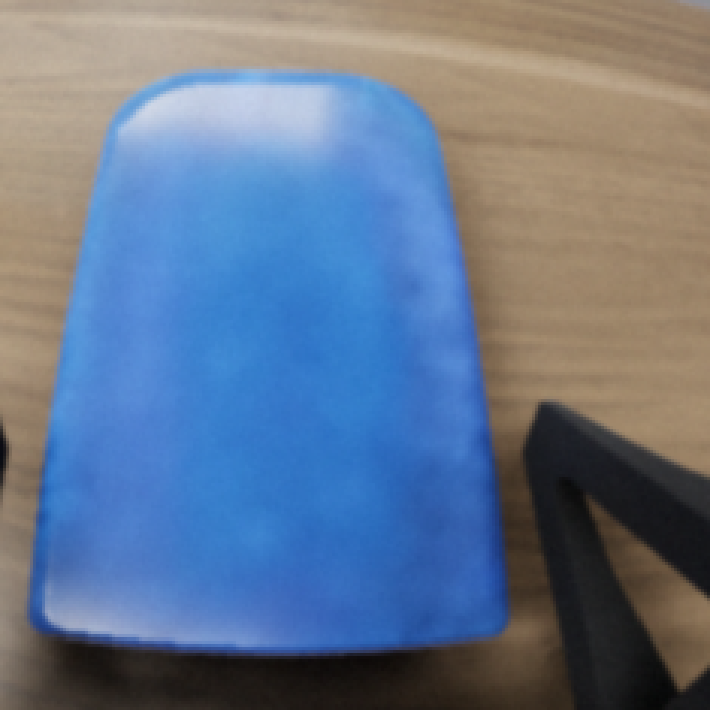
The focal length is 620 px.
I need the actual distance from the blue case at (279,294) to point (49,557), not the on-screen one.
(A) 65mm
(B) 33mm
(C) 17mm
A
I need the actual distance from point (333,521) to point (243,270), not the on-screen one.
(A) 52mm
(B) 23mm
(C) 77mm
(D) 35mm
A
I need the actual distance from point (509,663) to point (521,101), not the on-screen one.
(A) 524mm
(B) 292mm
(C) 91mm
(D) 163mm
D
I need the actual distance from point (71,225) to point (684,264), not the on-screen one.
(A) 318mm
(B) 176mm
B
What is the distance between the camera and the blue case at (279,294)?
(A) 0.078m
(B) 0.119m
B
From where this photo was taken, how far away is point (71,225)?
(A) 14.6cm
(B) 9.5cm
A
